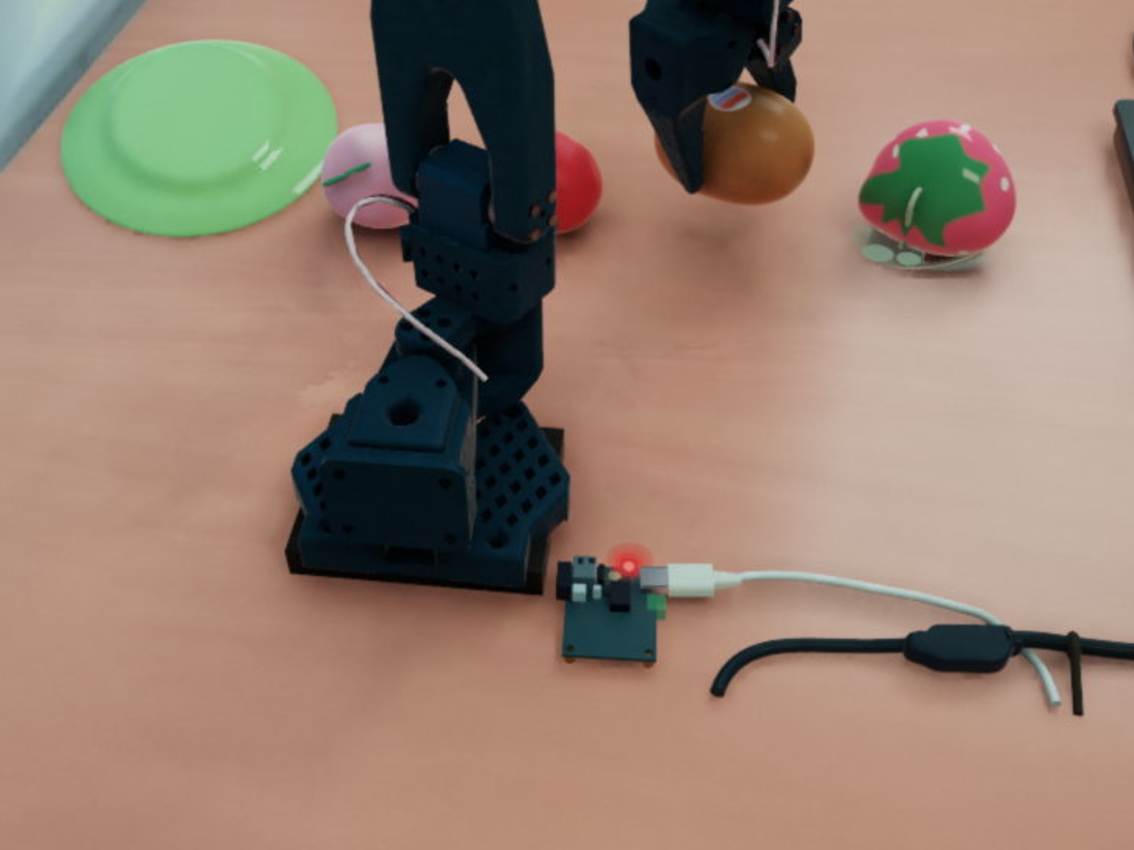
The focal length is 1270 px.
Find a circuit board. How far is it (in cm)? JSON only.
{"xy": [597, 603], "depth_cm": 46.8}
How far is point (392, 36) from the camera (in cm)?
42.1
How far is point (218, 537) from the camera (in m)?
0.514
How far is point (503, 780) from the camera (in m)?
0.425
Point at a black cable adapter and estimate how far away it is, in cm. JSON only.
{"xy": [956, 656], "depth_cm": 43.4}
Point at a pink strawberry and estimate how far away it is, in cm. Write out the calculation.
Location: (935, 171)
Edge pixels: (920, 268), (956, 120)
Apparent size = √((956 − 920)² + (268 − 120)²) = 152 px
Real size ≈ 7.0 cm
Depth = focal length × real size / apparent size = 1270 × 7.0 / 152 = 58.5 cm
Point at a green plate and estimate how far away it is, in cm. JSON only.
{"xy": [195, 171], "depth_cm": 69.0}
